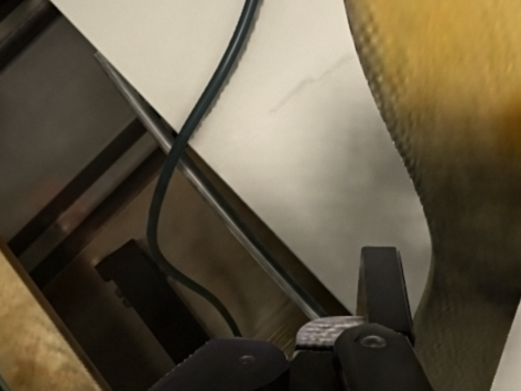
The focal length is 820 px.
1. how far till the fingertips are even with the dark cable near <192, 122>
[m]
0.404 meters forward.
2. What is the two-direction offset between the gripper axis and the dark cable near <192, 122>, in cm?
Move the gripper 12.4 centimeters to the left and 7.2 centimeters down.
